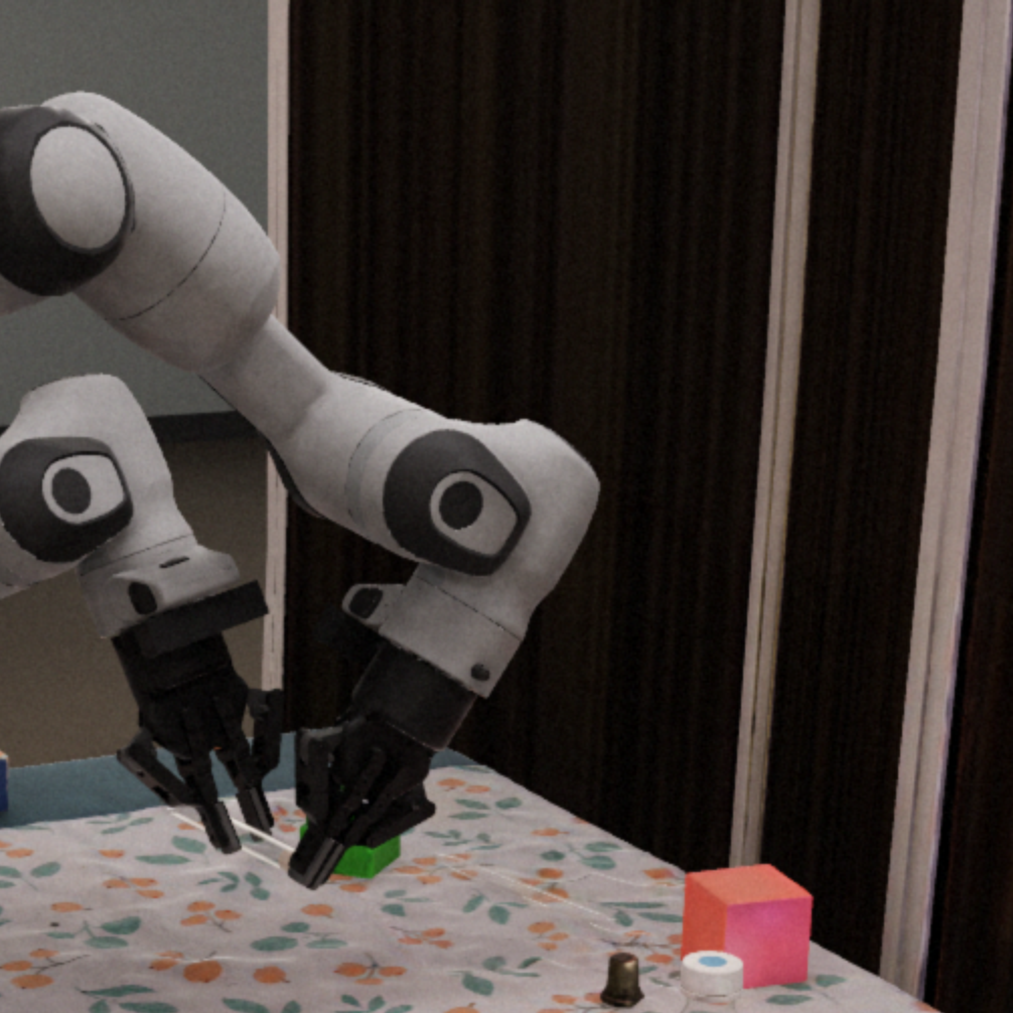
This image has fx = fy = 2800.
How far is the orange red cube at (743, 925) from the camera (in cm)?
213.9
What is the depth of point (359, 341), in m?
2.61
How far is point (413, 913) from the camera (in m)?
2.18
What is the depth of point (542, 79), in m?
2.56
